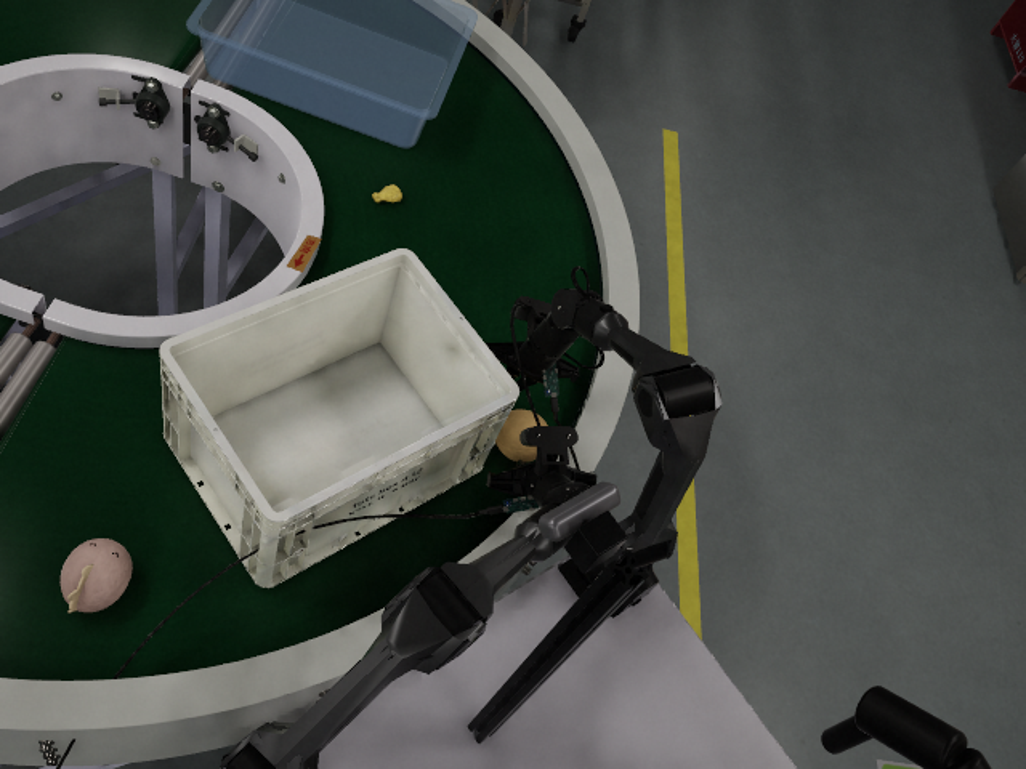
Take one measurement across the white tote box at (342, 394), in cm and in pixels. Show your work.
Actual span: about 46.1 cm
Edge pixels: (190, 480), (469, 324)
Apparent span = sqrt((469 - 190)^2 + (480 - 324)^2) = 320 px
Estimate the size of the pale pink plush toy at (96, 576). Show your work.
Actual span: about 9.2 cm
Edge pixels: (94, 538), (98, 610)
Apparent span = sqrt((98 - 94)^2 + (610 - 538)^2) = 72 px
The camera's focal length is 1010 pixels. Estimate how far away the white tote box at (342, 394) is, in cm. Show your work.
Distance from the camera = focal length * actual span / apparent span = 1010 * 46.1 / 320 = 145.5 cm
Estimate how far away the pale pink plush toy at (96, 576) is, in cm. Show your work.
Distance from the camera = focal length * actual span / apparent span = 1010 * 9.2 / 72 = 129.1 cm
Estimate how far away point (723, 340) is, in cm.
299.4
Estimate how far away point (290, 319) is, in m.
1.43
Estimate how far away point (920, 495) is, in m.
2.87
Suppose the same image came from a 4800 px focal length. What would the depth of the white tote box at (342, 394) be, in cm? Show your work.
Distance from the camera = focal length * actual span / apparent span = 4800 * 46.1 / 320 = 691.5 cm
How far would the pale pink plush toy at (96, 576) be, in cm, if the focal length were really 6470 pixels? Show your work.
Distance from the camera = focal length * actual span / apparent span = 6470 * 9.2 / 72 = 826.7 cm
